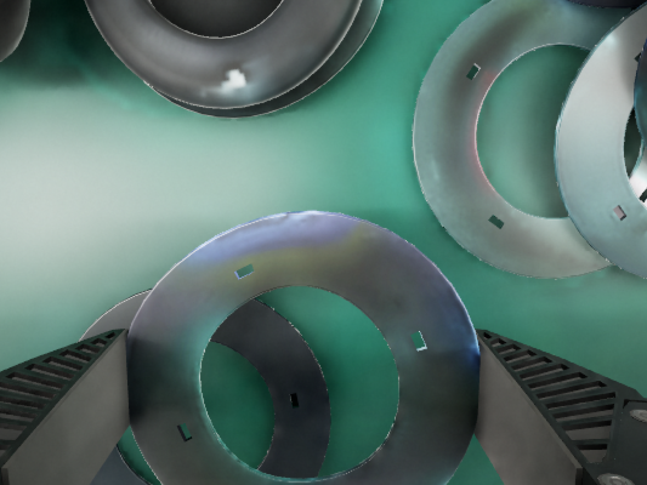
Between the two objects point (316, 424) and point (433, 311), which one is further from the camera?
point (316, 424)

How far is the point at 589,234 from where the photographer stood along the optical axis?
0.190 metres

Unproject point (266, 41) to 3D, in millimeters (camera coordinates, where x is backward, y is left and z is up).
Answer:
(-162, 17, 58)

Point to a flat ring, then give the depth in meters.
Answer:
[448,330], 0.148 meters

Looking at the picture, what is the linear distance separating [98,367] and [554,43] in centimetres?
17.1

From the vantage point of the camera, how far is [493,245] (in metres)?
0.193

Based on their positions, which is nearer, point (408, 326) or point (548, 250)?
point (408, 326)

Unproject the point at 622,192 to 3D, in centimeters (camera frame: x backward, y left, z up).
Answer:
(-18.8, -9.8, 1.7)

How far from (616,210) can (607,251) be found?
1.4 cm

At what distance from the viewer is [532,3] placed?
18.7 cm

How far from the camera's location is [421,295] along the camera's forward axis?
14.7 centimetres

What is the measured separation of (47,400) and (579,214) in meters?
0.165

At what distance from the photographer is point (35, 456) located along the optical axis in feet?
0.339

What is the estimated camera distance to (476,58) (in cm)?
18.8

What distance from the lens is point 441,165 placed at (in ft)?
0.624

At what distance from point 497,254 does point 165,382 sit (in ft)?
0.378

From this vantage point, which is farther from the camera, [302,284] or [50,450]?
[302,284]

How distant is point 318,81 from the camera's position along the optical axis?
0.182 m
